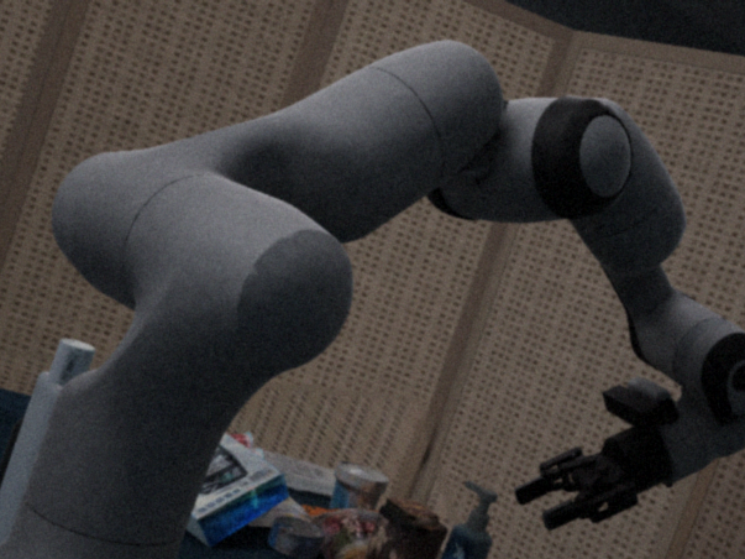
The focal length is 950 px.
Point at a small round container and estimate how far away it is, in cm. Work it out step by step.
Location: (286, 542)
Edges: (270, 529), (321, 546)
Size in the image = sqrt((321 - 270)**2 + (546 - 529)**2) = 54 px
Real size ~ 6.5 cm
Distance from the camera = focal length * real size / size in the image = 950 * 6.5 / 54 = 114.4 cm
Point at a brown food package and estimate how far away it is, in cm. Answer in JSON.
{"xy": [399, 526], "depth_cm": 108.8}
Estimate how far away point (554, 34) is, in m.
2.102
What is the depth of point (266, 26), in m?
2.036
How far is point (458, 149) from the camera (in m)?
0.753
